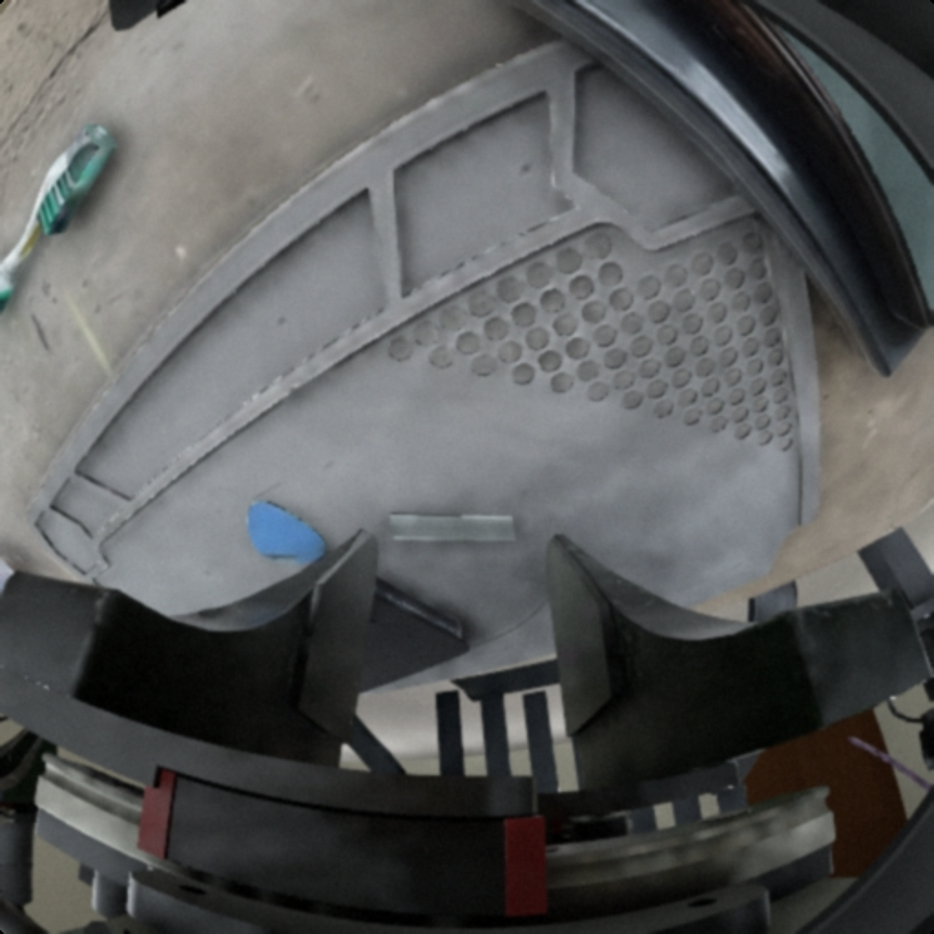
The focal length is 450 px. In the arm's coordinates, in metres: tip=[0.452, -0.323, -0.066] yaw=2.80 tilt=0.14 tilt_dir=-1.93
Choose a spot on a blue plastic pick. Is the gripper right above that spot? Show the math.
Blue plastic pick: pixel (267, 524)
Going straight down, the gripper lands at: (459, 508)
Gap right in the picture ≈ -0.070 m
Gap up in the picture ≈ -0.008 m
Picture right, in the arm's axes = (cos(yaw), sin(yaw)) = (cos(2.80), sin(2.80)) = (-0.942, 0.335)
Picture up, in the arm's axes = (-sin(yaw), cos(yaw)) = (-0.335, -0.942)
Move = gap right * picture right + gap up * picture up = -0.070 * (-0.942, 0.335) + (-0.008) * (-0.335, -0.942) = (0.069, -0.016) m
New position = tip + move = (0.452, -0.323) + (0.069, -0.016) = (0.521, -0.339) m
Length of the move = sqrt(0.069^2 + (-0.016)^2) = 0.071 m
Lined up (within 0.02 m)? 0.071 >= 0.02, so no
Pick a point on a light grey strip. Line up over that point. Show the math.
Light grey strip: pixel (400, 529)
Going straight down, the gripper lands at: (459, 508)
Gap right in the picture ≈ -0.020 m
Gap up in the picture ≈ -0.006 m
Picture right, in the arm's axes = (cos(yaw), sin(yaw)) = (cos(2.80), sin(2.80)) = (-0.942, 0.335)
Picture up, in the arm's axes = (-sin(yaw), cos(yaw)) = (-0.335, -0.942)
Move = gap right * picture right + gap up * picture up = -0.020 * (-0.942, 0.335) + (-0.006) * (-0.335, -0.942) = (0.021, -0.001) m
New position = tip + move = (0.452, -0.323) + (0.021, -0.001) = (0.473, -0.324) m
Length of the move = sqrt(0.021^2 + (-0.001)^2) = 0.021 m
Lined up before moving (within 0.02 m)? 0.021 >= 0.02, so no
